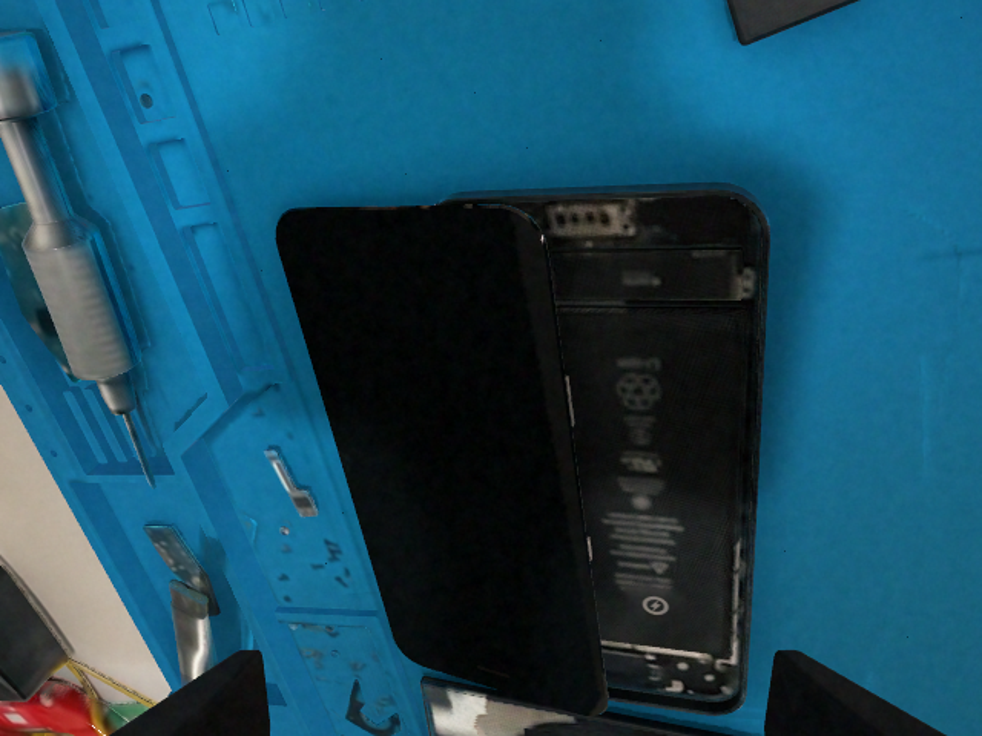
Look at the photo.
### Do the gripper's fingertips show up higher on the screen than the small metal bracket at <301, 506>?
No.

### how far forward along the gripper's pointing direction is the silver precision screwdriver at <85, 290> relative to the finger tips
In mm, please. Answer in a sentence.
Ignoring sideways offset, the silver precision screwdriver at <85, 290> is ahead of the fingertips along the gripper's axis by 91 mm.

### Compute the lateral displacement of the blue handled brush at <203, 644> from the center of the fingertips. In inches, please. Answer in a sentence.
Lining my fingers up with the blue handled brush at <203, 644> takes a sideways move of 3.2 in to the left.

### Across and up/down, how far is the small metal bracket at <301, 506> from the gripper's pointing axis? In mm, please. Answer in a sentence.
The in-plane displacement from the gripper axis to the small metal bracket at <301, 506> amounts to 54 mm to the left and 31 mm down.

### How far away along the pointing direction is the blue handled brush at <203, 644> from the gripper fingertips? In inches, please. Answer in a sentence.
The blue handled brush at <203, 644> lies ahead of the gripper tips, along the gripper axis, by 3.6 in.

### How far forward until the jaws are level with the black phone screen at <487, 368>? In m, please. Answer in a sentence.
Only counting the approach direction, the black phone screen at <487, 368> is forward of the fingertip plane by 0.070 m.

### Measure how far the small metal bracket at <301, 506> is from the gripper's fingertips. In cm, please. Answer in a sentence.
The distance separating the small metal bracket at <301, 506> from the fingertips is 12.3 cm.

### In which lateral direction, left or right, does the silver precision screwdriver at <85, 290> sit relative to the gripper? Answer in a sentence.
Aligning the TCP with the silver precision screwdriver at <85, 290> requires a shift to the left.

